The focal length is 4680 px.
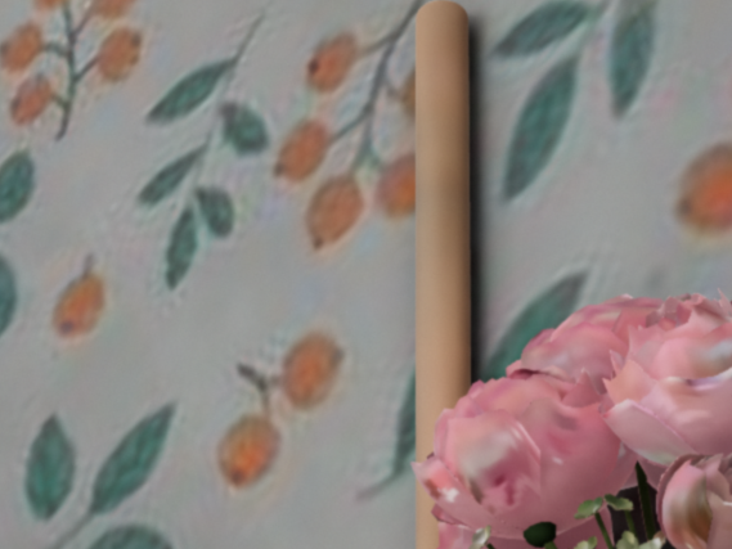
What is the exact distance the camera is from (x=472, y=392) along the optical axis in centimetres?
119.5

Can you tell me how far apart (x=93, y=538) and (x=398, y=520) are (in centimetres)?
11.6

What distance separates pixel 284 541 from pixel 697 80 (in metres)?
0.175

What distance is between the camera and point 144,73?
1.454 meters

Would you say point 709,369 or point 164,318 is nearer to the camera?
point 709,369

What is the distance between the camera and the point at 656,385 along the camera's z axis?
115.9 cm

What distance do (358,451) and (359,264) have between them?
6.2cm

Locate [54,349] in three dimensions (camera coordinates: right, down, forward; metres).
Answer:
(-0.094, 0.023, 1.425)

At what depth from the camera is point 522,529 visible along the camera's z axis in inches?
46.82

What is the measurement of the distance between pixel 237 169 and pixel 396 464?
13.6cm

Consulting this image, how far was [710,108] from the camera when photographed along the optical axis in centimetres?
129.6

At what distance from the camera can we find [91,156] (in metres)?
1.453

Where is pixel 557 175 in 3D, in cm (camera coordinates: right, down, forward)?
(5.4, -2.8, 132.2)

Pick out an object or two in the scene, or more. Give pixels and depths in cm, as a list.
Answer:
- wooden stick (443, 265): 131.5 cm

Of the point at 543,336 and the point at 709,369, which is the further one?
the point at 543,336

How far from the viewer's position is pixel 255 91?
55.83 inches

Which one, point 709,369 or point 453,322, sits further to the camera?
point 453,322

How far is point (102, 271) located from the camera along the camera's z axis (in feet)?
4.679
